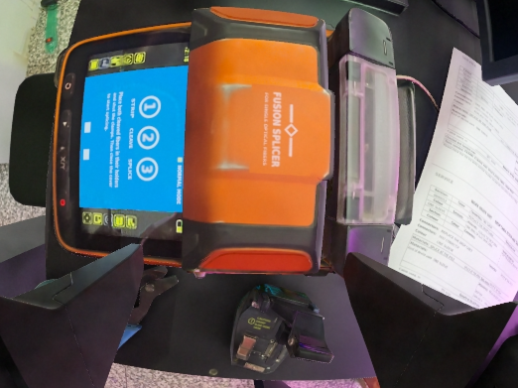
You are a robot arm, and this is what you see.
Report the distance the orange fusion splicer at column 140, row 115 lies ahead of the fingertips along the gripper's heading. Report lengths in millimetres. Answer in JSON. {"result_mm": 64}
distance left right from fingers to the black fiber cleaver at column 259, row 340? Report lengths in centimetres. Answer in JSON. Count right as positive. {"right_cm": 2.0}
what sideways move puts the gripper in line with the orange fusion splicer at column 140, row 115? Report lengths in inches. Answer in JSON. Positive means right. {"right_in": -2.1}
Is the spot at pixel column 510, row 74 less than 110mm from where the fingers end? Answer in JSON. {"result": false}
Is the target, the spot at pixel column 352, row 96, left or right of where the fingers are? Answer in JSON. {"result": "right"}
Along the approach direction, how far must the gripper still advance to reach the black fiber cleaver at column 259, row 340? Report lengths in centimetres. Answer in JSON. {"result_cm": 7.9}
